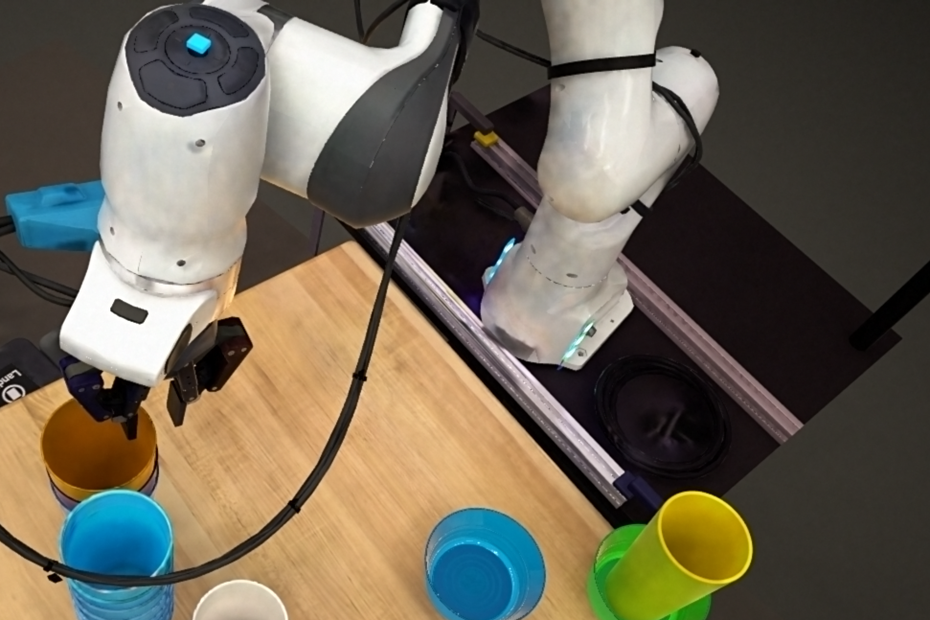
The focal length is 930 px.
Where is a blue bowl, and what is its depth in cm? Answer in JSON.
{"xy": [496, 577], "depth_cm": 93.4}
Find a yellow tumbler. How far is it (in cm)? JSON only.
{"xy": [701, 519], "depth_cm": 87.0}
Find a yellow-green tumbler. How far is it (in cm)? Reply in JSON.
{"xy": [638, 580], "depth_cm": 86.7}
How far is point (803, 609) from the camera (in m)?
2.056
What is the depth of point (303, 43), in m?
0.533
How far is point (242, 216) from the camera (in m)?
0.519
